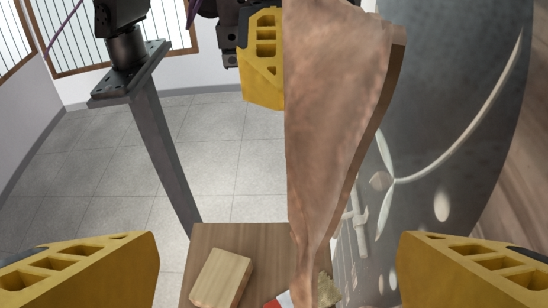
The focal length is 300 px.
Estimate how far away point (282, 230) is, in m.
0.488
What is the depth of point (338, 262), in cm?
101.4
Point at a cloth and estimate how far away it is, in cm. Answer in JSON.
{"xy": [327, 132], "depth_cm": 4.0}
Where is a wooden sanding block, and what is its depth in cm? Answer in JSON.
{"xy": [220, 298], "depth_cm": 37.9}
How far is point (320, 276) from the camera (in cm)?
41.6
